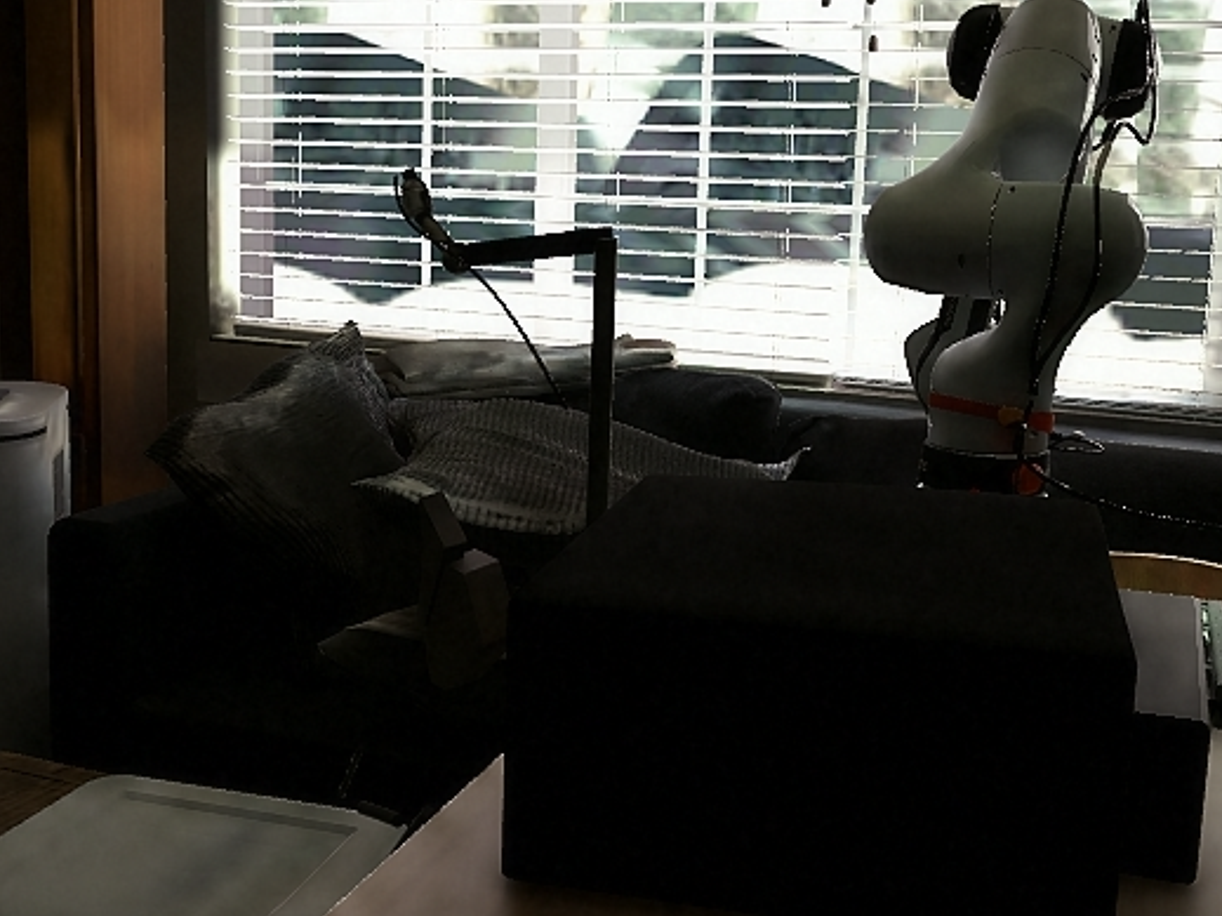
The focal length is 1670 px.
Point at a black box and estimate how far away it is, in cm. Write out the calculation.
Location: (759, 745)
Edge pixels: (506, 673), (1210, 743)
Apparent span = √((1210 − 506)² + (743 − 673)²) = 707 px
Real span ≈ 44.2 cm
Distance from the camera = focal length × real span / apparent span = 1670 × 44.2 / 707 = 104.4 cm
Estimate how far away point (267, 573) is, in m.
2.28
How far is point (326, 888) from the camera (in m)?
1.69
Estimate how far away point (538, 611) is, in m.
1.00
